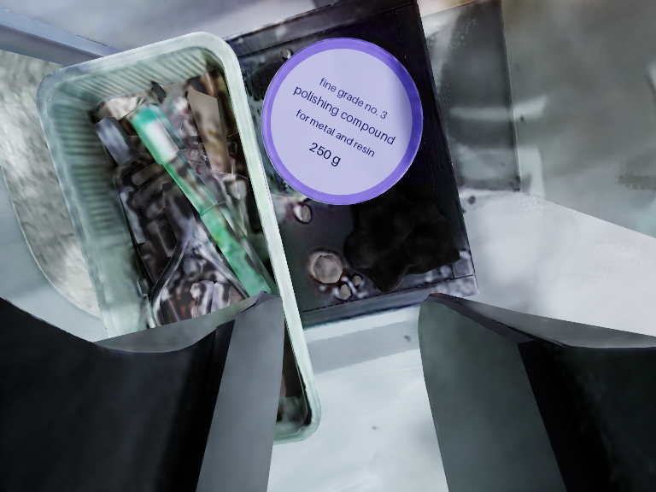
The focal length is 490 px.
Estimate how far from the lens the grey rectangular block seen at [110, 139] is.
[1] 33.9cm
[2] 18.2cm
Answer:
1
Estimate the camera's range to the brown angular block seen at [211, 126].
[1] 33.3cm
[2] 11.4cm
[3] 19.4cm
Answer:
1
How much distance separates the camera from the point at [514, 21]?
[1] 37.3cm
[2] 63.9cm
[3] 187.7cm
[4] 109.5cm
Answer:
2
